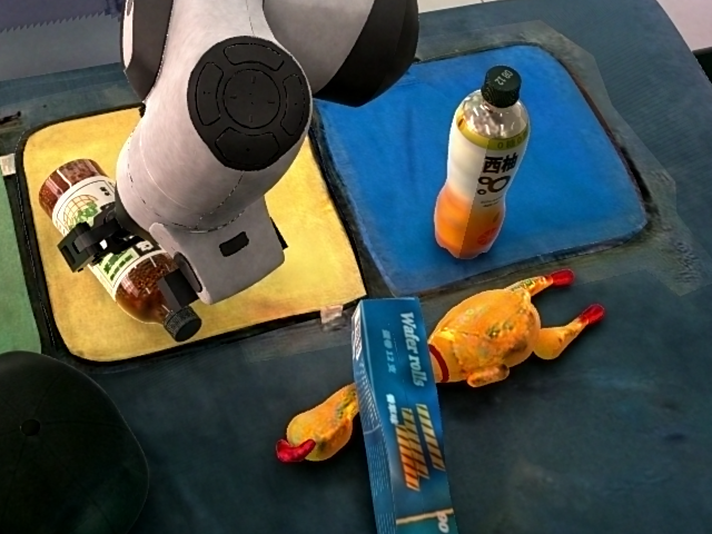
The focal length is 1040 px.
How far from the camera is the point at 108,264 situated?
89.2 cm

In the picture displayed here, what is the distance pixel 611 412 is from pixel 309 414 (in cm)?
27.4

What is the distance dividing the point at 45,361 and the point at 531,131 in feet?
1.831

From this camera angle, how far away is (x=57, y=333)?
0.910 m

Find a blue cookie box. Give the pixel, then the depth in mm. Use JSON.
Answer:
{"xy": [399, 496], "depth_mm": 799}

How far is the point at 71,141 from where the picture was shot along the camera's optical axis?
103.1 centimetres

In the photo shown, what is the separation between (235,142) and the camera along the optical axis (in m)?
0.559

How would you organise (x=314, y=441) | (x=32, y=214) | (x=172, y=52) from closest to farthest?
(x=172, y=52) → (x=314, y=441) → (x=32, y=214)

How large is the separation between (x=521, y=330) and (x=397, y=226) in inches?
7.25

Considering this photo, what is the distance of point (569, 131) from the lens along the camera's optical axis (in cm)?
110.6

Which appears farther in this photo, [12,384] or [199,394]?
[199,394]

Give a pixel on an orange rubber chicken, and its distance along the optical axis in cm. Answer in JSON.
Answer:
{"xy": [486, 319], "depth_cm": 89.0}

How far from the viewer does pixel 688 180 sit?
1.089m

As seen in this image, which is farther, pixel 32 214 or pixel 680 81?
pixel 680 81

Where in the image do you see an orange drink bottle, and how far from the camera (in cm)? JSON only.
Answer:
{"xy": [490, 134], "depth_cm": 85.9}

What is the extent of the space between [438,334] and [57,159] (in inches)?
16.26

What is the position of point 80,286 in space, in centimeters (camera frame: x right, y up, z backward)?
(-24.9, -1.8, -94.0)

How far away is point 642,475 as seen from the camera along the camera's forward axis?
0.895 meters

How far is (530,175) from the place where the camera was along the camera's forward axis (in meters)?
1.067

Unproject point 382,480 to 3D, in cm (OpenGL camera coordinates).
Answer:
(2.1, -16.8, -81.9)
